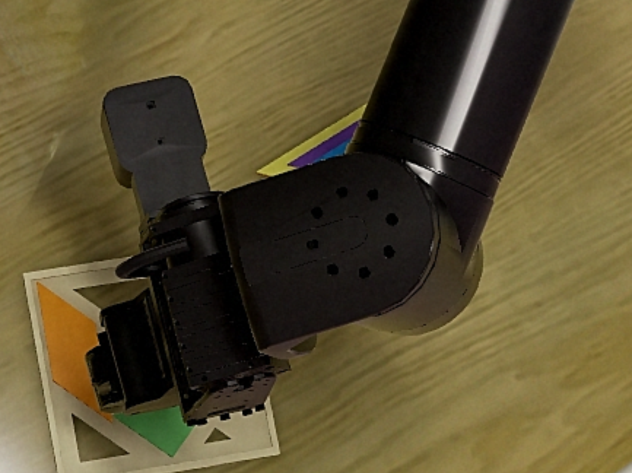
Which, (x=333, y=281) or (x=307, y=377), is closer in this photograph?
(x=333, y=281)

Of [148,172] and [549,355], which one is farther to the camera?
[549,355]

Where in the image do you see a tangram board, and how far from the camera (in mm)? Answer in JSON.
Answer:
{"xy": [259, 428], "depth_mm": 1581}

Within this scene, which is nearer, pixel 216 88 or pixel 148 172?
pixel 148 172

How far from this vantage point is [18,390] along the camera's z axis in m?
1.567

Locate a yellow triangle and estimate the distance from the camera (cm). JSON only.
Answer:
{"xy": [348, 120], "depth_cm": 163.3}

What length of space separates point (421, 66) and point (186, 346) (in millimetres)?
178

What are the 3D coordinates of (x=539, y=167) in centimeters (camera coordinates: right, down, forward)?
(13.8, -4.3, 165.1)

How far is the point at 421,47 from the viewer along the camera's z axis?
1.274m

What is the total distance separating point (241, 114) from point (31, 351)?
195 mm

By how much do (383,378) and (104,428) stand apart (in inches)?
6.70

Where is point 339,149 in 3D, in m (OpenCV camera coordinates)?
(0.014, -0.052, 1.618)

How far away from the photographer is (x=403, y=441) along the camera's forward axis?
159.6 centimetres

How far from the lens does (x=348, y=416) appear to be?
1.594m

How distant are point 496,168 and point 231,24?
397 millimetres

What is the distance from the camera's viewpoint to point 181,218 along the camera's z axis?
1.309m

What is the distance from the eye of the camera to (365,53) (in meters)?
1.651

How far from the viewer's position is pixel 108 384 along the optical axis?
143.4 cm

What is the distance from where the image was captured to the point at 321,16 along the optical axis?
1653 millimetres
